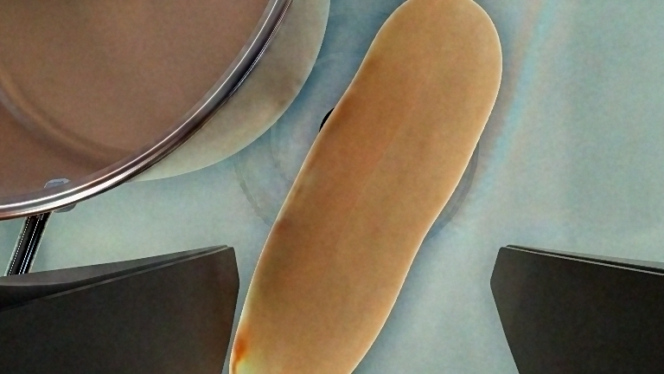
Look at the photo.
Seen from the camera, which is farther off, pixel 128,234 or the orange brown bread roll @ 345,287? Reply in plain English.
Answer: Given pixel 128,234 and the orange brown bread roll @ 345,287, the farther one from the lens is pixel 128,234.
What's the depth of pixel 341,356 in this frame? No need to be exact. Reply in plain English.
Answer: The range from the camera to pixel 341,356 is 0.11 metres.
which is nearer, pixel 484,227 or pixel 488,48
Reply in plain English.
Answer: The nearer to the camera, of pixel 484,227 and pixel 488,48, is pixel 488,48.
